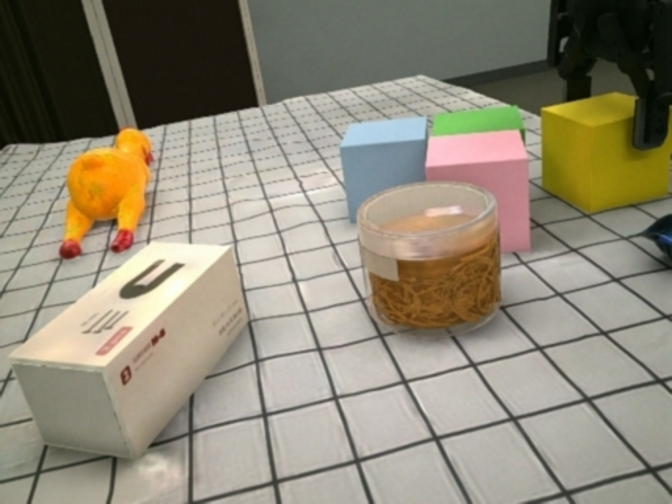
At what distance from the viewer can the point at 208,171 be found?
2.464 feet

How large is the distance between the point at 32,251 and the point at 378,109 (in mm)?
510

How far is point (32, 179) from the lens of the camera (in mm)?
823

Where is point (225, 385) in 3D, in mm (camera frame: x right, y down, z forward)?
(-63, 75, 358)

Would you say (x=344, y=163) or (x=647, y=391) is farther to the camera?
(x=344, y=163)

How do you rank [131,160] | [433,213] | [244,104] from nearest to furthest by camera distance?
[433,213] < [131,160] < [244,104]

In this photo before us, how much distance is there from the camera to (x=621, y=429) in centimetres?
28.6

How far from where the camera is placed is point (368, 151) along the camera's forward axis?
511 mm

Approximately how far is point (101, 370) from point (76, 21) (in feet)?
3.68

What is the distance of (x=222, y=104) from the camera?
1.64 metres

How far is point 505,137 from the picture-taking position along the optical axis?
469 millimetres

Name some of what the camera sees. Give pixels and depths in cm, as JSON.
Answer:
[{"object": "orange rubber chicken", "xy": [92, 183], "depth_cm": 61.0}, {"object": "green cube", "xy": [466, 122], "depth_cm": 51.8}, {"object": "white cardboard box", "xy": [96, 377], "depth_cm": 29.2}]

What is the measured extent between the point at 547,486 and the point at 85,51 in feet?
4.05

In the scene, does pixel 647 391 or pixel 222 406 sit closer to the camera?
pixel 647 391

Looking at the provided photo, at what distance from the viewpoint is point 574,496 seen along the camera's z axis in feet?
0.84

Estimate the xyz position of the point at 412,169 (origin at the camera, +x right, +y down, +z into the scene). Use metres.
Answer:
(0.062, -0.066, 0.512)

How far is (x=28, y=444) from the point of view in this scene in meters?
0.34

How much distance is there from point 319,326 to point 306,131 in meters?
0.50
